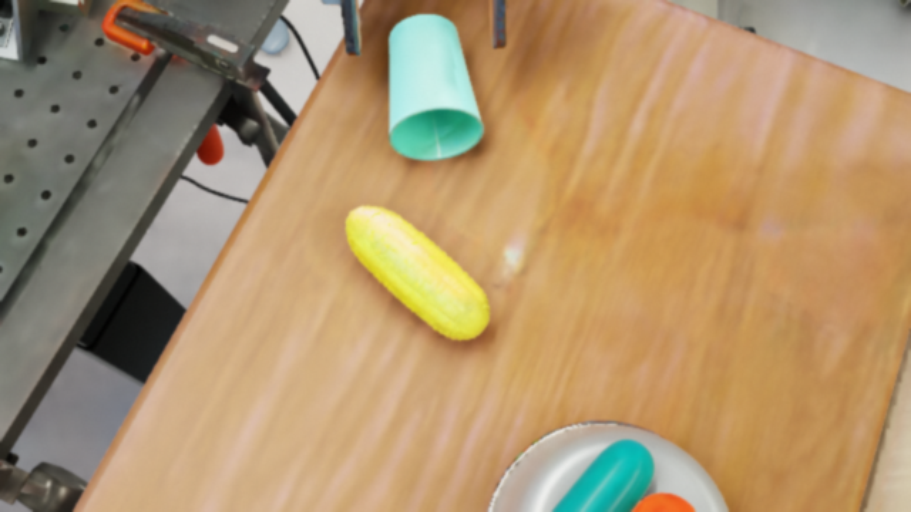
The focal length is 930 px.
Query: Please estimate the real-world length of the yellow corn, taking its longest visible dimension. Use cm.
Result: around 9.0 centimeters
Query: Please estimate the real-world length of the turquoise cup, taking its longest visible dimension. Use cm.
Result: around 7.7 centimeters
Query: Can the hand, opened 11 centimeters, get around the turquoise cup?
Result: yes
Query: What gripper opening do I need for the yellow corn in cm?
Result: around 3.3 centimeters
